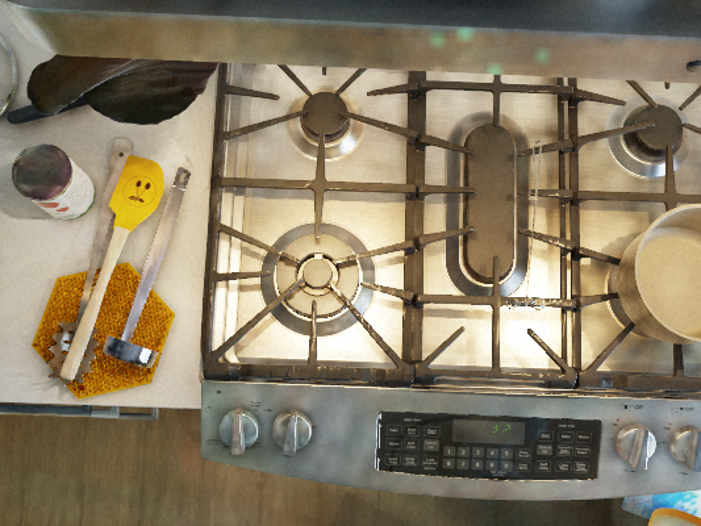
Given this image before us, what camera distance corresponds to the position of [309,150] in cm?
124.5

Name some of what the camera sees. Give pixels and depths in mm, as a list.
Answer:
- yellow spatula [145, 175]: 1205 mm
- pasta server [58, 355]: 1140 mm
- steel pot [676, 291]: 1140 mm

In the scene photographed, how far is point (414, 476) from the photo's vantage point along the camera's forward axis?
1145 millimetres

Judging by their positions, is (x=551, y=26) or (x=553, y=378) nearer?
(x=551, y=26)

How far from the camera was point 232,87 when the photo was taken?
1.188m

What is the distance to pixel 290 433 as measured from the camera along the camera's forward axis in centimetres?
109.9

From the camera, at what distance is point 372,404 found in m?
1.130

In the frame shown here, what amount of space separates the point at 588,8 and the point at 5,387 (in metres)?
0.994

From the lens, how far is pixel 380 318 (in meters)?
1.207

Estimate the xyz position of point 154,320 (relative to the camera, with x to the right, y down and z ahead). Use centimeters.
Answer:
(-26.7, 7.8, 117.3)

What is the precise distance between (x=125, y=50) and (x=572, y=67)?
22.2cm

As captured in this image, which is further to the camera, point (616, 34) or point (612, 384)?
point (612, 384)

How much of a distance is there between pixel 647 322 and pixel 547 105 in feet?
1.223

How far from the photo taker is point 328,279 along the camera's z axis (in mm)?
1166

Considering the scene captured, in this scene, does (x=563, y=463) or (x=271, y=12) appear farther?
(x=563, y=463)

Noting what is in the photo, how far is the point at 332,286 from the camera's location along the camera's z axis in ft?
3.741

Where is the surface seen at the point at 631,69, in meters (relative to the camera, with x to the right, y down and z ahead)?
(0.139, -0.096, 0.423)

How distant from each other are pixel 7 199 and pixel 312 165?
0.429 metres
